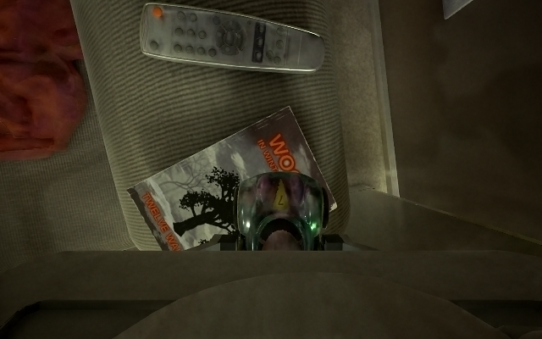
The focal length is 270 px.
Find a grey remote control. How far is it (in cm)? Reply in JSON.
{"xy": [163, 25], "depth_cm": 23.7}
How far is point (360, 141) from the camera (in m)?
0.980
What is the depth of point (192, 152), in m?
0.278
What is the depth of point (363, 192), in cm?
86.8
